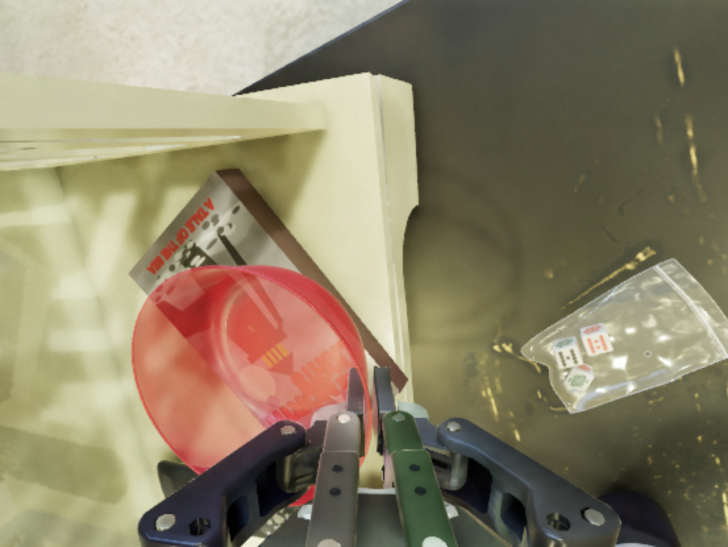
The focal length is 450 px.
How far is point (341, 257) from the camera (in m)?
0.281
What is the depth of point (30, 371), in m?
0.327
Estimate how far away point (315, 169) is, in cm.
26.6
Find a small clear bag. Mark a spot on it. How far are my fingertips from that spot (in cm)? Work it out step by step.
Where the fingertips would meet: pixel (367, 387), depth ~ 20.6 cm
Small clear bag: pixel (598, 359), depth ~ 31.4 cm
Ahead = object depth - fingertip depth = 31.4 - 20.6 = 10.8 cm
Right of the fingertips ~ 16.3 cm
Down from the fingertips ~ -0.2 cm
Distance = sqrt(ahead**2 + right**2 + down**2) = sqrt(10.8**2 + 16.3**2 + (-0.2)**2) = 19.6 cm
